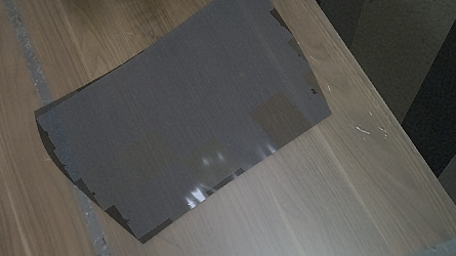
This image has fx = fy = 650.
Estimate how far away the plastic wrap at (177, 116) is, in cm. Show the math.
Real size ~ 41.3 cm
Edges: (76, 186), (294, 37)
Size in the image = sqrt((294 - 76)**2 + (186 - 37)**2) = 264 px
Distance from the camera = focal length * real size / size in the image = 650 * 41.3 / 264 = 101.7 cm
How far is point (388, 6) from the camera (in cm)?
210.2
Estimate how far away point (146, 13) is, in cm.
110.2
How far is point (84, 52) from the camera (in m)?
1.07
